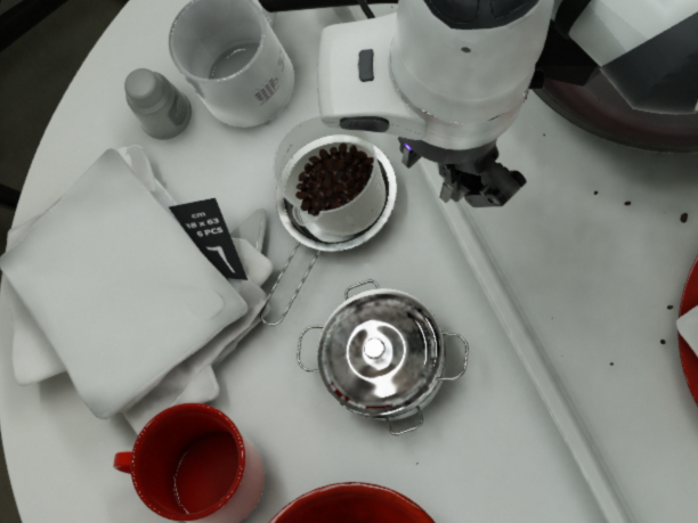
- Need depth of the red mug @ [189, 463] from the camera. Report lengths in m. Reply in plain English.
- It's 1.39 m away.
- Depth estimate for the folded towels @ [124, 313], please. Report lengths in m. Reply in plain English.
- Maybe 1.36 m.
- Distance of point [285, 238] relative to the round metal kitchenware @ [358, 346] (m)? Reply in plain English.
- Roughly 0.14 m in a straight line.
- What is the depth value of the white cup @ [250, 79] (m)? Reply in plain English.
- Depth: 1.39 m.
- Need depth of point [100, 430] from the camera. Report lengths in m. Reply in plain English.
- I'd say 1.41 m.
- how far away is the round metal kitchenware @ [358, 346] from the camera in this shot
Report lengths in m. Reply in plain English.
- Looks like 1.33 m.
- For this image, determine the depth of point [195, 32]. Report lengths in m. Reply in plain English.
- Depth: 1.43 m.
